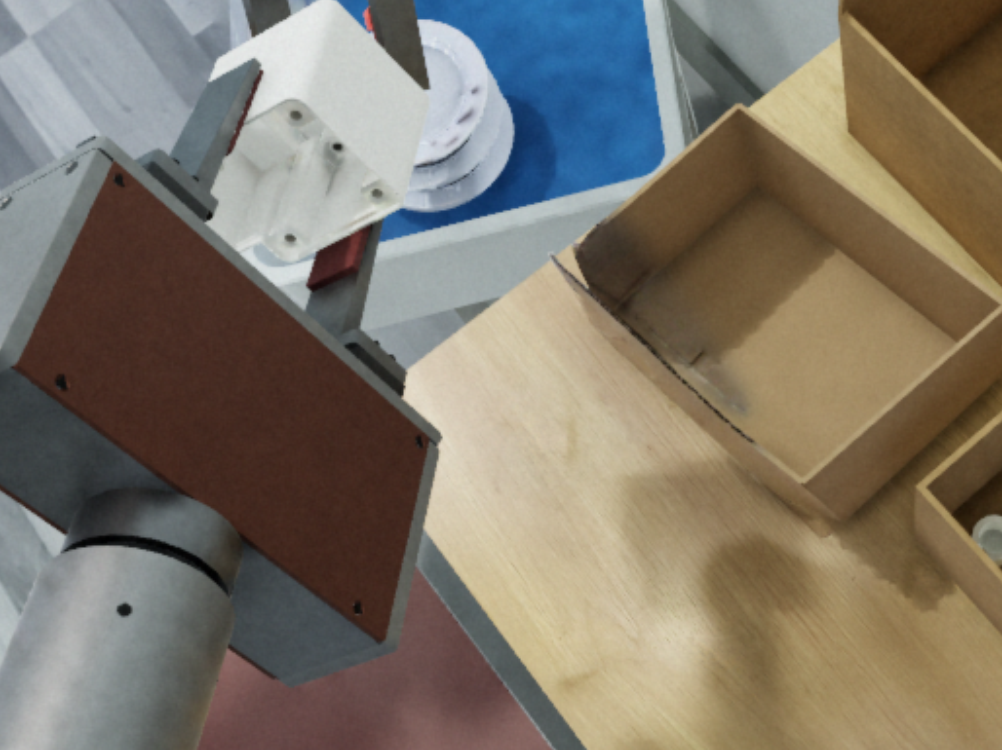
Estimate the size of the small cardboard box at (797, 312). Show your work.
Real span: about 18.0 cm
Endpoints: (651, 178), (933, 438)
Span in the image = sqrt((933 - 651)^2 + (438 - 178)^2) = 384 px
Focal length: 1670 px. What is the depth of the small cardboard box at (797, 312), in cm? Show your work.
Depth = focal length * real span / span in the image = 1670 * 18.0 / 384 = 78.3 cm
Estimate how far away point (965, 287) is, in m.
0.736
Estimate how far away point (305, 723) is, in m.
1.265
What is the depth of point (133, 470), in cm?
43.7
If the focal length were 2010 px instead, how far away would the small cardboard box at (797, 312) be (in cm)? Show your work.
Depth = focal length * real span / span in the image = 2010 * 18.0 / 384 = 94.2 cm
